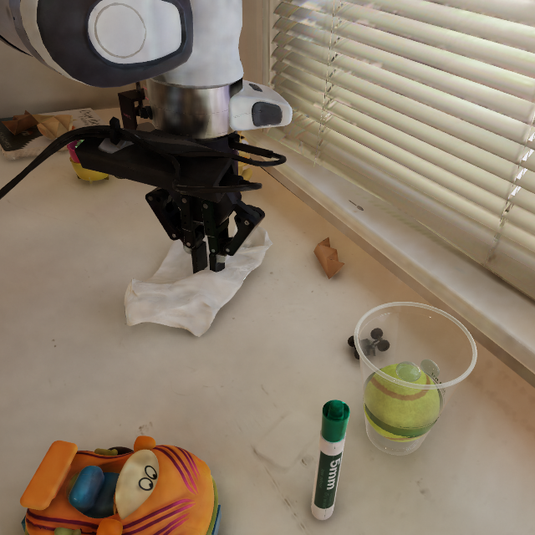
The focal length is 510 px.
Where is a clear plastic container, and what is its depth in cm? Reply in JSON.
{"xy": [415, 332], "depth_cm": 44.5}
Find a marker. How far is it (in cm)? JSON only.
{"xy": [328, 474], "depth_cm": 35.0}
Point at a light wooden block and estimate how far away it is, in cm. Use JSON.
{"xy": [46, 128], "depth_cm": 85.2}
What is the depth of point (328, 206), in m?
0.671
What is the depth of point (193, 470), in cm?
35.3
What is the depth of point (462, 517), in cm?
39.7
